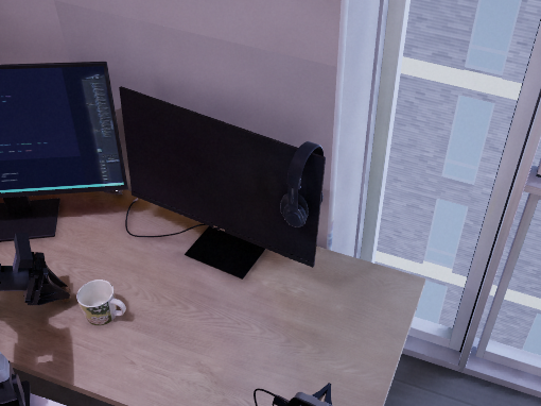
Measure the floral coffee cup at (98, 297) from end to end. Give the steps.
Actual span ≈ 10.6 cm
Edge pixels: (90, 281), (110, 321)
Apparent span = √((110 - 90)² + (321 - 281)²) = 45 px
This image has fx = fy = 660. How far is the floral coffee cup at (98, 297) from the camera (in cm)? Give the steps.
Depth = focal length × actual span / apparent span = 660 × 10.6 / 45 = 155.5 cm
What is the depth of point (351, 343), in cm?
157.5
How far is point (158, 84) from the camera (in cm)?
163.8
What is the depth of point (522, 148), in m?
1.780
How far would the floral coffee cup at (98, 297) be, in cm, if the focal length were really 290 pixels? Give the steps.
Depth = focal length × actual span / apparent span = 290 × 10.6 / 45 = 68.3 cm
